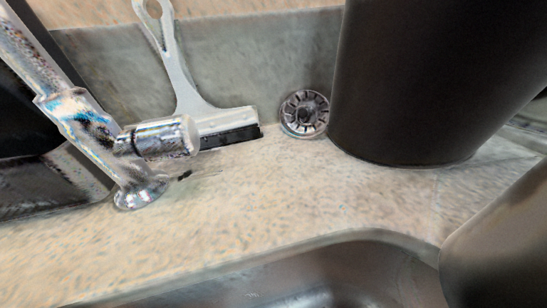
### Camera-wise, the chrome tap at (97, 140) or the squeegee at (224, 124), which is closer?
the chrome tap

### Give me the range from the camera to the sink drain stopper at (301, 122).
0.209 meters

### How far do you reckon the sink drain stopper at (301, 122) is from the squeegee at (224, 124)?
0.094 meters

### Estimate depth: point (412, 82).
0.106 meters

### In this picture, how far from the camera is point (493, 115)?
0.109 meters

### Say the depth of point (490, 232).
0.062 meters

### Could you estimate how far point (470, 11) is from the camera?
0.080 meters

